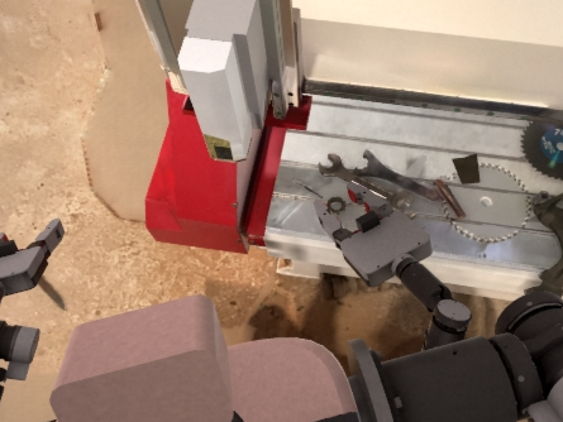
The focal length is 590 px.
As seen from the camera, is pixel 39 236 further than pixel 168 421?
Yes

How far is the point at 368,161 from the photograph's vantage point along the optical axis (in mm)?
1375

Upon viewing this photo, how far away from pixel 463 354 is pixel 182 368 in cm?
35.9

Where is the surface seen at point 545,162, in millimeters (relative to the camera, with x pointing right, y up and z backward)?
(613, 113, -1344)

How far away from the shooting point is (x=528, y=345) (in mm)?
631

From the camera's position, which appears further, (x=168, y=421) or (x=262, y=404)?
(x=262, y=404)

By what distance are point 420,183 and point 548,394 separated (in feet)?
2.563

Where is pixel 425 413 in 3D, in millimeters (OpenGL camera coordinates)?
(147, -207, -595)

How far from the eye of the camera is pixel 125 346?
39.7 centimetres

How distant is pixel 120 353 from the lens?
0.391 meters

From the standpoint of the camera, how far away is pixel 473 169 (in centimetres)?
135.0

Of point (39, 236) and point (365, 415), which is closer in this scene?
point (365, 415)

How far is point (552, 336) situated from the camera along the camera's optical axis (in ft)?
2.047

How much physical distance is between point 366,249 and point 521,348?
19.77 inches

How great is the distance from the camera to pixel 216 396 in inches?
15.49

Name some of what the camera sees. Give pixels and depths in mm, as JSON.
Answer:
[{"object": "open-end wrench", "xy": [337, 163], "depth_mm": 1371}, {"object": "dark flat wrench", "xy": [382, 171], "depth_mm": 1362}, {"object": "blue black saw blade", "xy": [547, 163], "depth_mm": 1342}]

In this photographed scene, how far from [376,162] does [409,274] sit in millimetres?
414

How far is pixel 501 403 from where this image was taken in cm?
59.8
